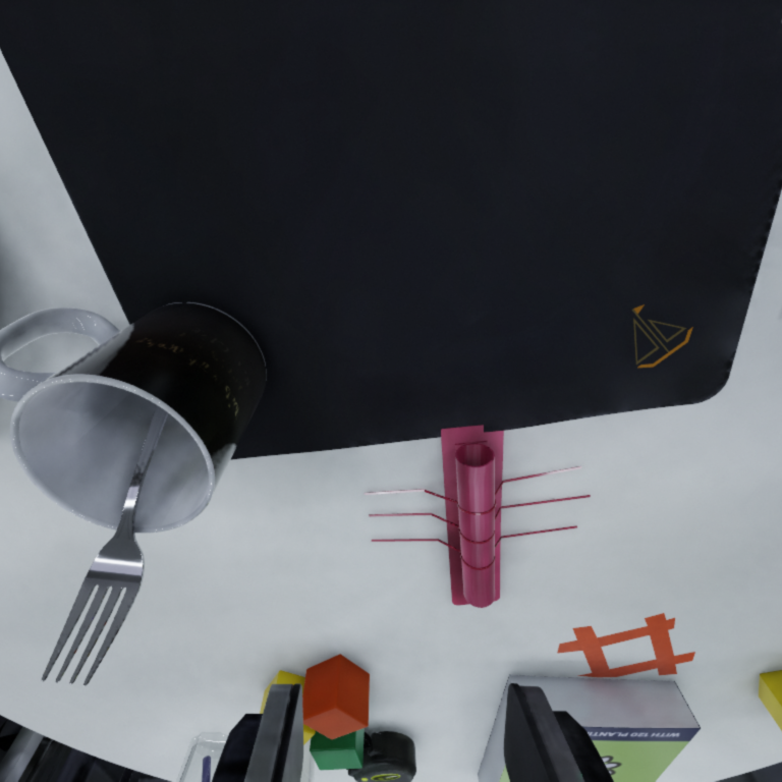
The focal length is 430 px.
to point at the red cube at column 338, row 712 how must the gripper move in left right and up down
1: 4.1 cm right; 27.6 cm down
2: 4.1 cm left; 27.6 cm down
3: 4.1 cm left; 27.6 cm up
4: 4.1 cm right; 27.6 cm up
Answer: 2
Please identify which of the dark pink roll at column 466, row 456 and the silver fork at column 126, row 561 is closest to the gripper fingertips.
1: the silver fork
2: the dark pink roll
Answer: 1
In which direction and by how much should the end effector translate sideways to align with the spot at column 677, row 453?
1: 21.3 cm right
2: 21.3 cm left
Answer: 1
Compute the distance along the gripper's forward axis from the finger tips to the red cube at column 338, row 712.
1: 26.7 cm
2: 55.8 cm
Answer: 1
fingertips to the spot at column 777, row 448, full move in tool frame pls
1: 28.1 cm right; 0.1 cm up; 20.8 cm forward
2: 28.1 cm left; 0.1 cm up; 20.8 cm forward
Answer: 1
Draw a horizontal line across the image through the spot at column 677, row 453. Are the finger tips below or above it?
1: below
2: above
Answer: 1
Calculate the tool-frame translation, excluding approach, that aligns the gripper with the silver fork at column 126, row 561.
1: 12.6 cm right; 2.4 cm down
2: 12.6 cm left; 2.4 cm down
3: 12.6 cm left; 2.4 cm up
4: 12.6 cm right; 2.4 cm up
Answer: 2
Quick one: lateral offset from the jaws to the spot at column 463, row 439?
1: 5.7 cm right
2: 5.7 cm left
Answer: 1
